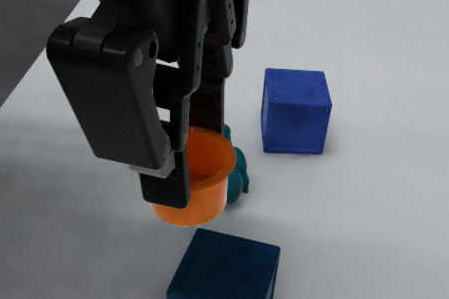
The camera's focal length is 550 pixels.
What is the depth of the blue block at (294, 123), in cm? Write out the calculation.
True size ≈ 7.4 cm
Opposite edges: (293, 153), (298, 70)
Apparent size = sqrt((298 - 293)^2 + (153 - 70)^2) = 83 px
Distance = focal length * true size / apparent size = 550 * 7.4 / 83 = 49.0 cm
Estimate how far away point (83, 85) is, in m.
0.18
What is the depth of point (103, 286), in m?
0.37
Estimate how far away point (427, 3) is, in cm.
75.3
